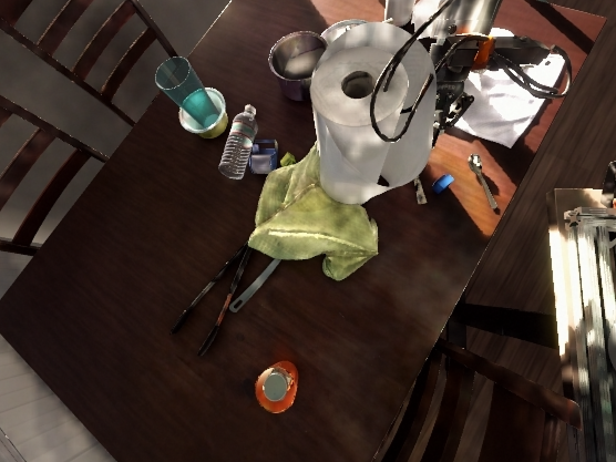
Which is the more faraway one, the clear water bottle at (238,144) or the green cloth at (327,223)? the clear water bottle
depth check: the surface at (161,434) beyond the surface at (491,83)? no
What's the z-distance of the tape dispenser at (267,165) from the camera? No need to be exact. Say it as you would aloud. sixty centimetres
Is the surface at (581,331) less than 84 centimetres from the camera? yes
Ranking the surface at (490,172) and the surface at (311,442) by distance from the camera, which comes out farther? the surface at (490,172)
what is distance of the surface at (180,383) to the camera
No need to be exact. Say it as you would aloud. fifty-three centimetres
